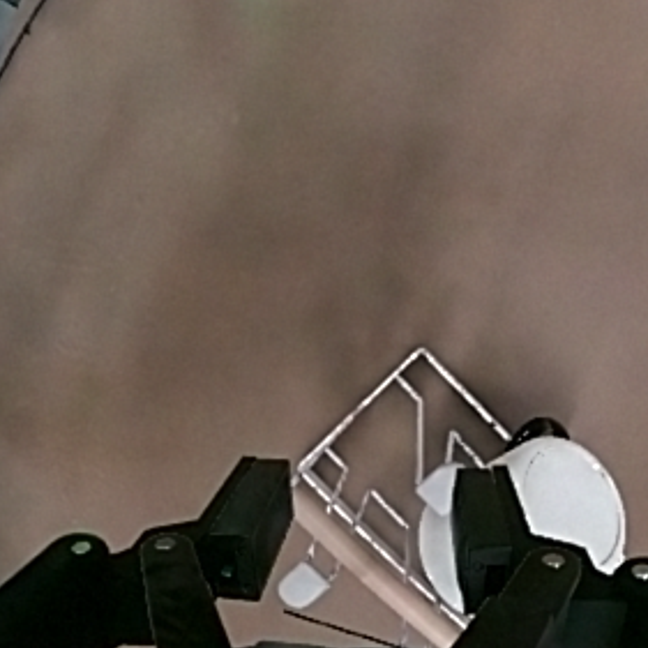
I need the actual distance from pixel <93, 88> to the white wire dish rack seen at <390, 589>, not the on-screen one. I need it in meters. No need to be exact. 0.47 metres.
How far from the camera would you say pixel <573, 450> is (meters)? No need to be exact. 0.27 metres.
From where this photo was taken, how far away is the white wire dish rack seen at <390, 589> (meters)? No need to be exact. 0.23 metres.
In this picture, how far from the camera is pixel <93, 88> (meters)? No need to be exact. 0.46 metres.
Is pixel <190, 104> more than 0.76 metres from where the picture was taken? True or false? False.
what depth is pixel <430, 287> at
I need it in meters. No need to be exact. 0.39 metres.
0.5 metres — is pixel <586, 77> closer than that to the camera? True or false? True.
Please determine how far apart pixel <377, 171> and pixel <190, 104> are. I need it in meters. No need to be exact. 0.17 metres.
